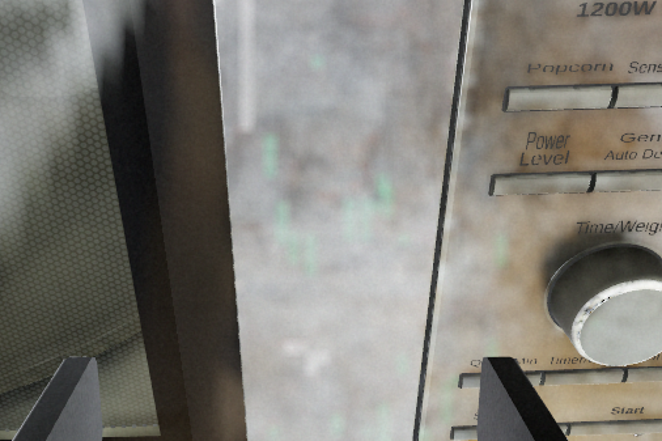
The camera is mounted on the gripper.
Image up/down needed from the gripper's centerline for the point at (315, 212) ... up
shift to point the fingers at the point at (255, 111) ... 0.007 meters to the left, 0.058 meters up
tool tip to the point at (255, 111) along axis ... 0.006 meters
the point at (315, 212) lateral position vs fingertips ... 0.006 meters to the right
the point at (414, 352) offset from gripper (L/R) ... 0.033 meters to the right
the point at (414, 352) distance along gripper axis ... 0.026 meters
